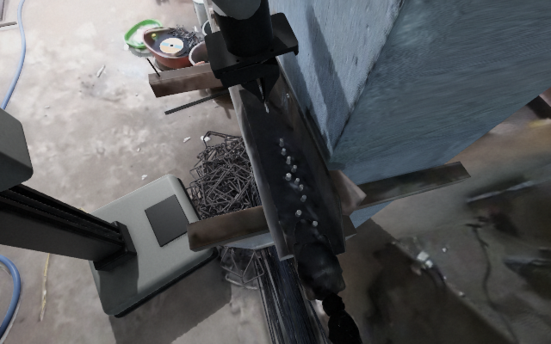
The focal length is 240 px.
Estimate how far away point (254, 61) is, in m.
0.270
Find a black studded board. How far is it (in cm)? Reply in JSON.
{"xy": [319, 216], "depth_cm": 31.1}
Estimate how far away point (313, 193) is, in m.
0.325
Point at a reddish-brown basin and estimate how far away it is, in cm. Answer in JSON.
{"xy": [183, 59], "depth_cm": 169.6}
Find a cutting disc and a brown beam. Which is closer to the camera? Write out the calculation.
Cutting disc: at (166, 41), depth ≈ 175.4 cm
Brown beam: at (406, 189), depth ≈ 50.1 cm
Depths: 50.1 < 175.4
Closer: brown beam
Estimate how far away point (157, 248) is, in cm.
105.0
